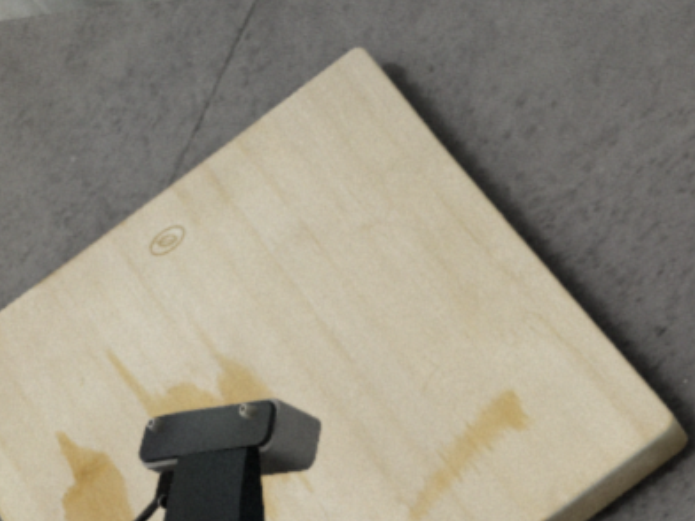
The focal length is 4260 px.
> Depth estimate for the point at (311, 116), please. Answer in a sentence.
I'd say 2.12 m.
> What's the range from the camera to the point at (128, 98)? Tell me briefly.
Looks like 2.24 m.
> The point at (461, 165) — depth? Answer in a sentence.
The camera is 2.06 m from the point at (461, 165).
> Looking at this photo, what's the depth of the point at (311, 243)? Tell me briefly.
Looks like 2.05 m.
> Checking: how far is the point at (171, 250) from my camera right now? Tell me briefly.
2.10 m or so.
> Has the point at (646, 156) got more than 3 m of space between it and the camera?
Nope
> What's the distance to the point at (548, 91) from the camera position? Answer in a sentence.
It's 2.07 m away.
